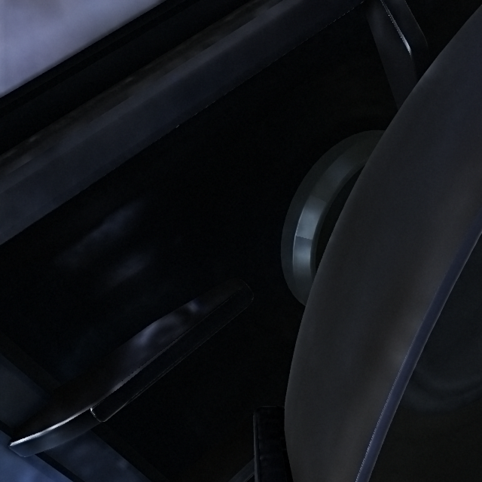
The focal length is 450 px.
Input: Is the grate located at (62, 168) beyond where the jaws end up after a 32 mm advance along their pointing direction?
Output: No
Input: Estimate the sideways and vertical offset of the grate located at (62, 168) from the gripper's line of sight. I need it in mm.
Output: left: 50, up: 57
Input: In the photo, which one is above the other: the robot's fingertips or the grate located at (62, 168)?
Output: The grate located at (62, 168)
